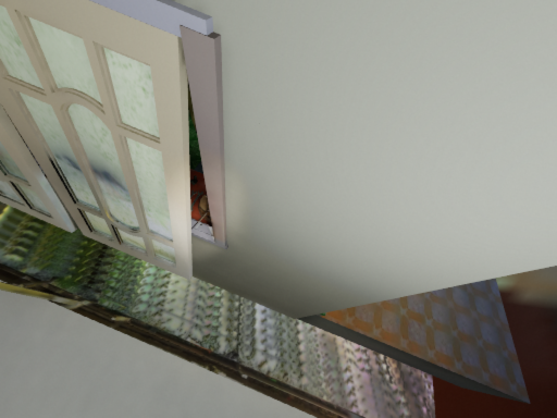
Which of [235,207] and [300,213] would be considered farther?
[235,207]

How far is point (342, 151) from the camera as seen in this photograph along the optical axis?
45.8cm

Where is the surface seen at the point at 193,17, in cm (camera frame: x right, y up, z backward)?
(-13.9, 31.1, -32.9)

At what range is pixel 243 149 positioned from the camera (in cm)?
55.4

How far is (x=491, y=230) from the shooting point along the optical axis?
49.3cm

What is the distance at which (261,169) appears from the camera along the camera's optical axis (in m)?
0.59

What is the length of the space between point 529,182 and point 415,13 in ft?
1.23

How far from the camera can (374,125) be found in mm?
390

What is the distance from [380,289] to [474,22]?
3.238 ft

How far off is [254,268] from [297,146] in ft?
3.60

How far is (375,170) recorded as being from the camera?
46.7cm

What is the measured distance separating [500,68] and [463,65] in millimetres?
44

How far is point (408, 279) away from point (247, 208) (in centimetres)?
70.5

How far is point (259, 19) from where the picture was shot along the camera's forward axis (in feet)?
1.05

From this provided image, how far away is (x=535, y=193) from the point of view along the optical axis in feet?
1.28

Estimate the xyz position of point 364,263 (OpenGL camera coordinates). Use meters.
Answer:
(0.356, -0.226, -0.834)

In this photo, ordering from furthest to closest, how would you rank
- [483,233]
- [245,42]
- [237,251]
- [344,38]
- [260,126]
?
[237,251] → [483,233] → [260,126] → [245,42] → [344,38]

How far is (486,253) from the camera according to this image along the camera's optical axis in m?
0.56

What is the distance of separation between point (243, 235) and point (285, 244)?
8.98 inches

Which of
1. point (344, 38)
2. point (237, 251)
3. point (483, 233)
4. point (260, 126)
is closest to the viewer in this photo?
point (344, 38)

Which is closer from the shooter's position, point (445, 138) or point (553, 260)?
point (445, 138)

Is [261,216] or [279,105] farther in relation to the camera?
[261,216]

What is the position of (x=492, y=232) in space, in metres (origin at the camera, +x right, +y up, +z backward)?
(0.525, -0.057, -0.497)
